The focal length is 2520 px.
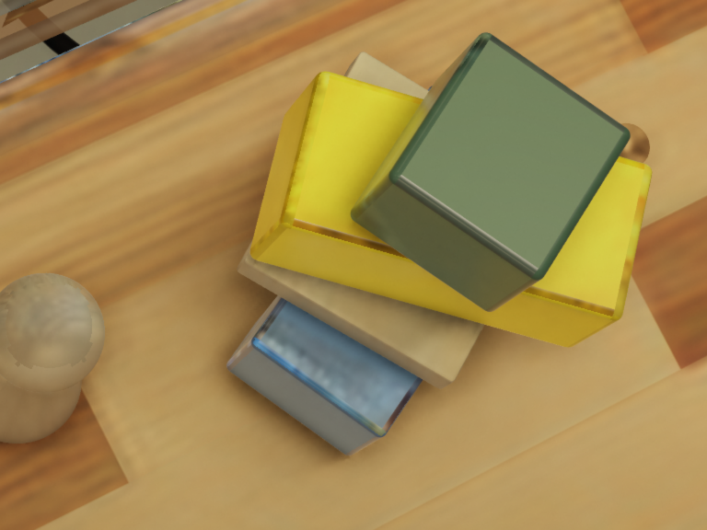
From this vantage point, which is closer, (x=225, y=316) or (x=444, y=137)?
(x=444, y=137)

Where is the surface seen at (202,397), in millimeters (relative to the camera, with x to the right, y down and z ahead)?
(-28, 25, 472)

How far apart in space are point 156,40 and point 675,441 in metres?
0.127

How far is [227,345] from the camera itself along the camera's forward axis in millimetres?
475

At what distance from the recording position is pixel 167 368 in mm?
471

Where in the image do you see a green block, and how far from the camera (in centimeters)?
[502,177], 39.0 centimeters

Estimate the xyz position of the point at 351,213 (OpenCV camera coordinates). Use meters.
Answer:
(0.000, -0.009, 0.412)

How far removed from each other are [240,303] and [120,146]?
3.8cm

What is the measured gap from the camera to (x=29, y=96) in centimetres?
47.6

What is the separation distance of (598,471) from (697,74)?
84mm

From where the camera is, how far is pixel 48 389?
41.3 centimetres

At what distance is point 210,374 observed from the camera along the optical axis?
0.473 meters

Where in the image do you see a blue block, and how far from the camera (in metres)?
(347, 377), 0.448 metres

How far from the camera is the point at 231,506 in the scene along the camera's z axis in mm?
469

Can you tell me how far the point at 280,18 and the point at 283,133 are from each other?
0.058 metres

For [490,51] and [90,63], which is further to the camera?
[90,63]

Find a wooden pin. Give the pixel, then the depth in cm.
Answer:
(38, 346), 40.6 cm

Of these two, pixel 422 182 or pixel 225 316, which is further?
pixel 225 316

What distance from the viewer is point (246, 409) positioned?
1.552ft

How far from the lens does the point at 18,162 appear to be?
47.3 cm
